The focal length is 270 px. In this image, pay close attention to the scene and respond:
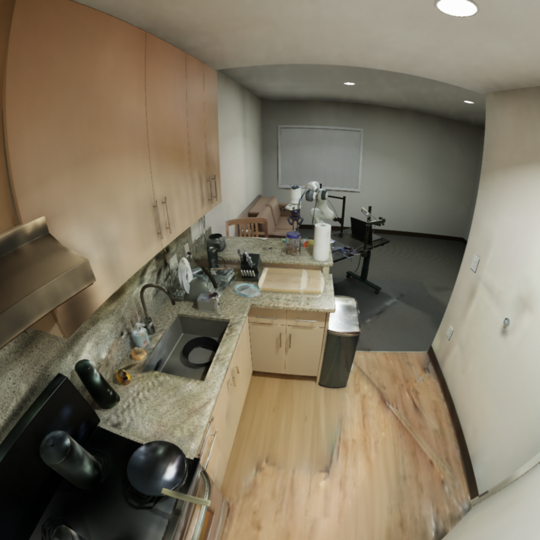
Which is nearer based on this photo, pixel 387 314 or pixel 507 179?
pixel 507 179

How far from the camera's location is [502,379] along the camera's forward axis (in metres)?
1.145

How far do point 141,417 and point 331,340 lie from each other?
1.371 metres

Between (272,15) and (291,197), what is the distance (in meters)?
1.373

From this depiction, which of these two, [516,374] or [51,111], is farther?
[516,374]

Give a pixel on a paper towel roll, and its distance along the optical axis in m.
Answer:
[326,228], 1.981 m

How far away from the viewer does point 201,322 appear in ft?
5.585

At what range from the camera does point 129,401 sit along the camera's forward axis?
1052mm

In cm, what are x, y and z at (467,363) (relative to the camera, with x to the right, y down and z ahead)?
(156.0, 73.5, 161.0)

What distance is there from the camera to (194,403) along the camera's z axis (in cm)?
107.9

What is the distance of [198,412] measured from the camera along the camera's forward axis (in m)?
1.039

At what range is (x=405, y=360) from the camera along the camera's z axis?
230.4cm

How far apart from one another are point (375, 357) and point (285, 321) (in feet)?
3.831

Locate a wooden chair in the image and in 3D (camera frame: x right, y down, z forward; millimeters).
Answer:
(248,219), at (-240, -565, 2945)

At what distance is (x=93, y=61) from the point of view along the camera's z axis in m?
0.529

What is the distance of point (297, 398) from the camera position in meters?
2.025

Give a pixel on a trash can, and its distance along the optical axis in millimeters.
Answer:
(339,373), 2007 millimeters

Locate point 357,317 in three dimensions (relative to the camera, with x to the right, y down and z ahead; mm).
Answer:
(679, 365, 1963)

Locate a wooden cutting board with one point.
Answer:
[315, 285]

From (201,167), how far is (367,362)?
2.202m

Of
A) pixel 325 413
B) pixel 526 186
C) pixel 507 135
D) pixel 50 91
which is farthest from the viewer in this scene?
pixel 325 413
